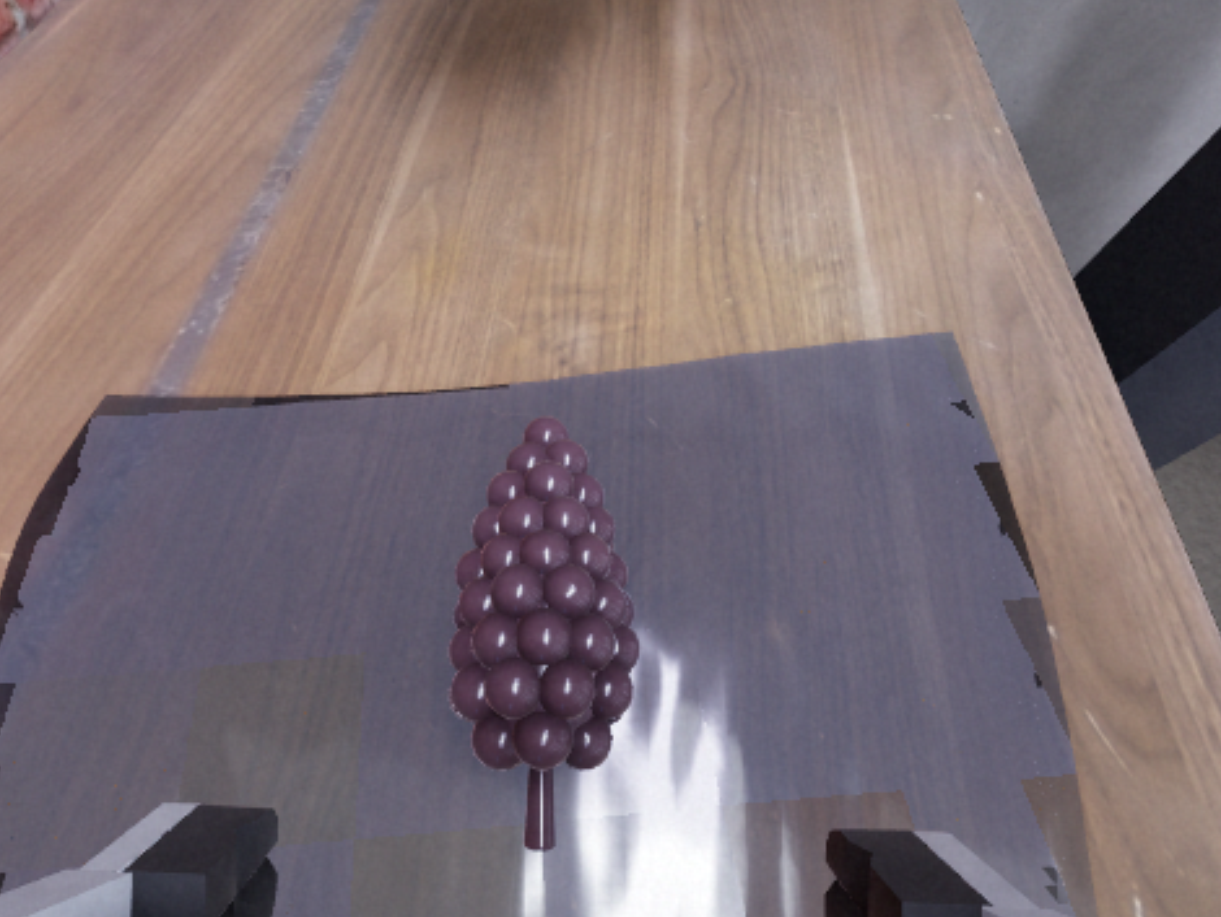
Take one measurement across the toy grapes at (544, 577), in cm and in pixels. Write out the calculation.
Physical size ≈ 14.1 cm
Edge pixels: (544, 415), (544, 851)
Size in the image = 851 - 415 = 436 px
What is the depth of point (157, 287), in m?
0.332
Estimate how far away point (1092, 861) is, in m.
0.195
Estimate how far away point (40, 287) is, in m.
0.333
